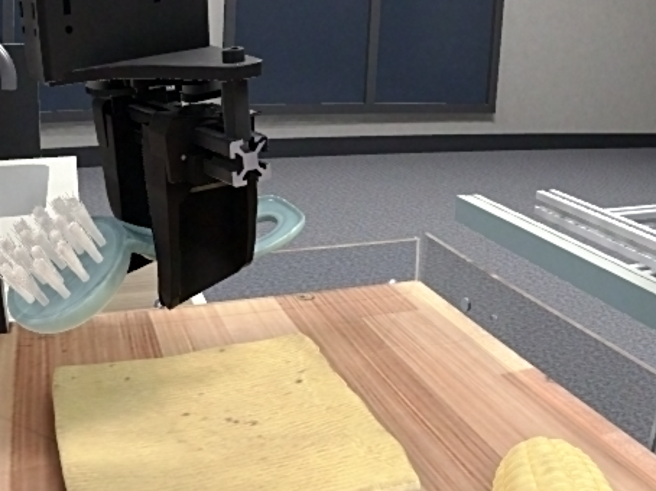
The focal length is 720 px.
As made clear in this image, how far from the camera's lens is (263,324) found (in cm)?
31.8

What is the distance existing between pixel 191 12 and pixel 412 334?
180mm

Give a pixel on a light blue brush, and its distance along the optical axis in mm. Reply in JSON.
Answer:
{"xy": [83, 276], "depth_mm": 186}

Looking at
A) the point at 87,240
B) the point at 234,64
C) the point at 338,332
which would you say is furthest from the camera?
the point at 338,332

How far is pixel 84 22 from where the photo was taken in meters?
0.166

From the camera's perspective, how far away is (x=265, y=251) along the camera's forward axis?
8.63 inches

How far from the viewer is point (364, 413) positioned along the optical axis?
0.759 ft

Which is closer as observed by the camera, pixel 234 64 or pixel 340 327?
pixel 234 64

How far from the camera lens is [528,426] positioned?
0.240 m

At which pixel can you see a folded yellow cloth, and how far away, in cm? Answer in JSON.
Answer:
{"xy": [137, 422], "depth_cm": 22.6}

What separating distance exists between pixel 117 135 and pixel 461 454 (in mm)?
146

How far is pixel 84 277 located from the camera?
0.611 feet

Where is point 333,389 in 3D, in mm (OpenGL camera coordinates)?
(1, -50, -250)

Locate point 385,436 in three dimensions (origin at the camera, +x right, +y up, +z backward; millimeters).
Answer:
(17, -60, -221)

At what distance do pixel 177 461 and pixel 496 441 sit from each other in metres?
0.104

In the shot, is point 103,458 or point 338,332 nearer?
point 103,458

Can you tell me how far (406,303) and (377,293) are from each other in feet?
0.059

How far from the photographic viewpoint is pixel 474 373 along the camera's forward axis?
27.8cm

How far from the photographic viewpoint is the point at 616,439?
0.229m
